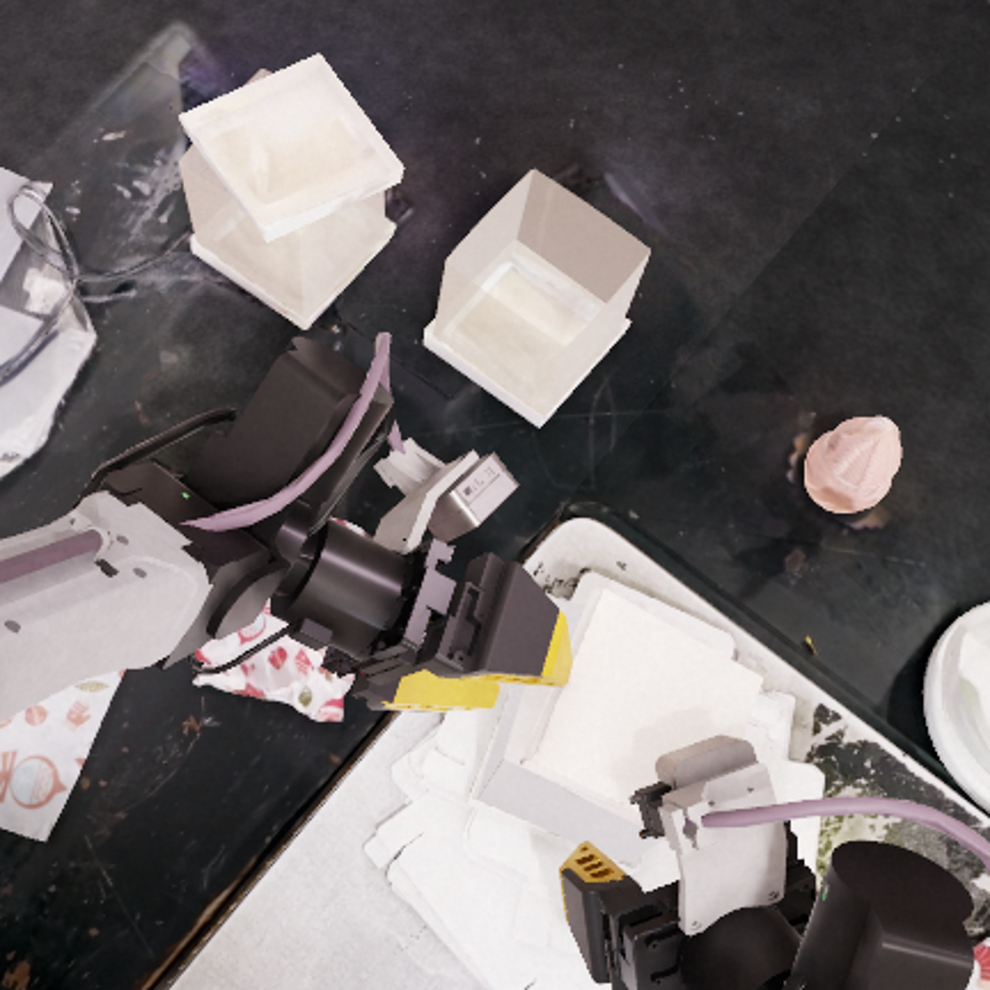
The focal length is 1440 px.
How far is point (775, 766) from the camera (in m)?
0.85
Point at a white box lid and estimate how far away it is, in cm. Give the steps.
Position in the image: (283, 124)
Edge pixels: (220, 180), (364, 114)
Span in pixels = √((364 - 220)² + (180 - 114)²) = 158 px
Real span ≈ 10.4 cm
Depth = focal length × real span / span in pixels = 1440 × 10.4 / 158 = 94.8 cm
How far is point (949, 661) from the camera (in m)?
0.91
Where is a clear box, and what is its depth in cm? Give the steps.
Position in the image: (548, 372)
Edge pixels: (480, 368), (595, 208)
Span in pixels = √((595 - 480)² + (368 - 208)²) = 197 px
Real span ≈ 12.6 cm
Depth = focal length × real span / span in pixels = 1440 × 12.6 / 197 = 92.1 cm
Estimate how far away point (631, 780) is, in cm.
72.5
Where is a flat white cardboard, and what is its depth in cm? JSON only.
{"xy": [482, 890], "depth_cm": 81.0}
